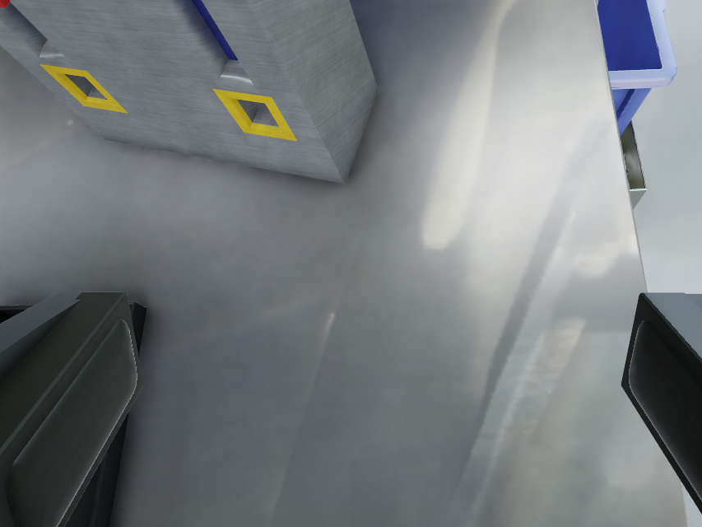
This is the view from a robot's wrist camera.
[INFO] camera-to-spot at pixel (179, 255) distance: 366 millimetres
[INFO] depth of the spot at pixel (420, 205): 340 millimetres
[INFO] the spot at pixel (281, 327) camera depth: 334 millimetres
[INFO] which farther the spot at pixel (560, 426) vs the spot at pixel (557, 5): The spot at pixel (557, 5)
[INFO] true distance the spot at pixel (560, 426) to the spot at pixel (420, 205): 135 millimetres
[INFO] the spot at pixel (606, 394) distance from lens: 283 millimetres
[INFO] the spot at pixel (198, 435) range from camera: 323 millimetres
[INFO] the spot at pixel (198, 435) ↔ the spot at pixel (557, 5) distance: 319 millimetres
